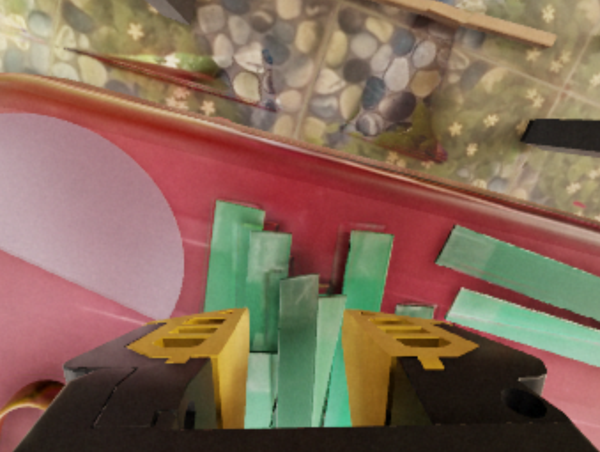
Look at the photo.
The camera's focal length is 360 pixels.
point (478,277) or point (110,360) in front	point (110,360)
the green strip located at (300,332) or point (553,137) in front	the green strip located at (300,332)
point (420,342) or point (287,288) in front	point (420,342)
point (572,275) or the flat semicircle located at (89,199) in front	the flat semicircle located at (89,199)
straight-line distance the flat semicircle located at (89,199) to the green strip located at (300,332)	9.0 cm
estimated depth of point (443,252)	13.9 cm
